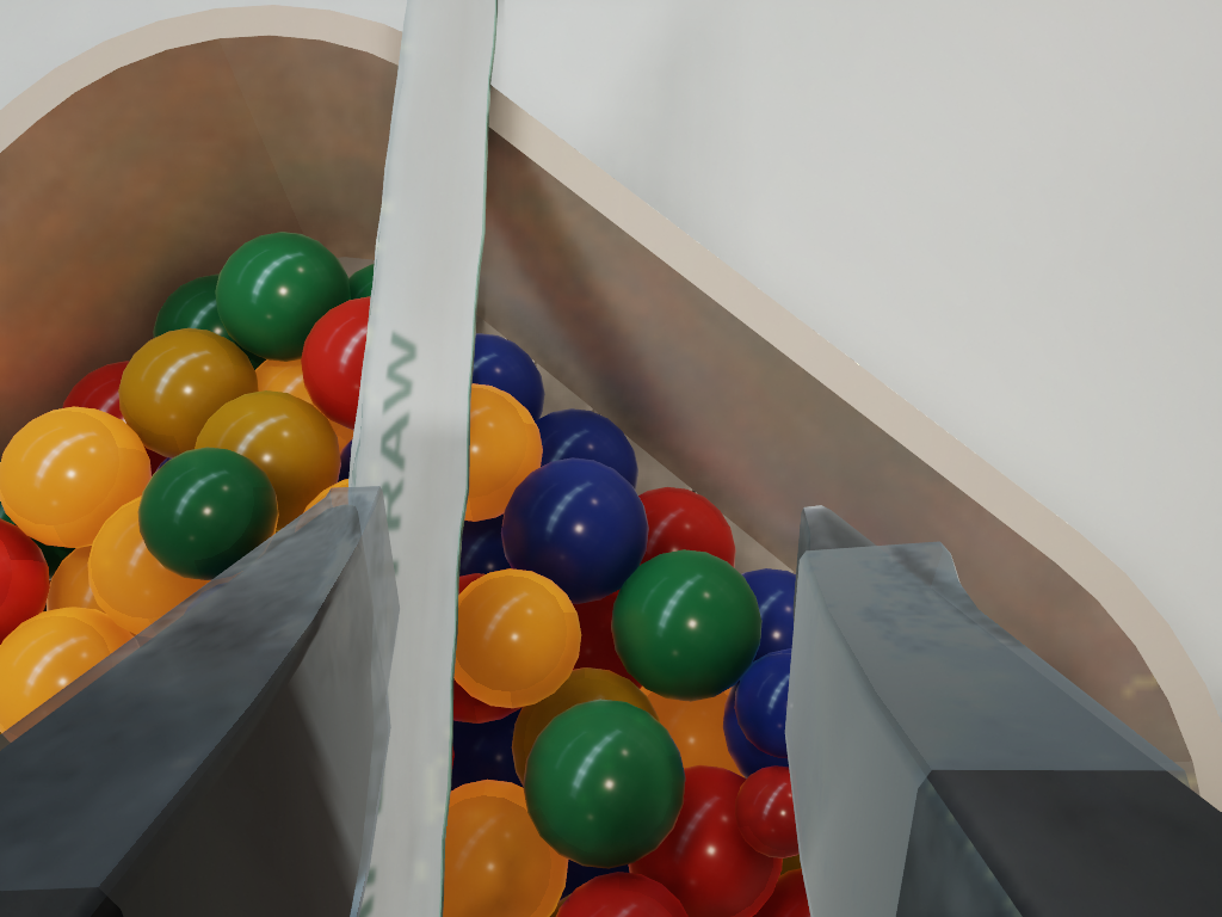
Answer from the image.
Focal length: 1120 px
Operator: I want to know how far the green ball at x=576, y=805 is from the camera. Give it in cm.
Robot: 11.6 cm
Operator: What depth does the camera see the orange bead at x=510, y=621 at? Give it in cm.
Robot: 12.2 cm
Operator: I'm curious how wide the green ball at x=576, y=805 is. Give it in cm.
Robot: 1.7 cm
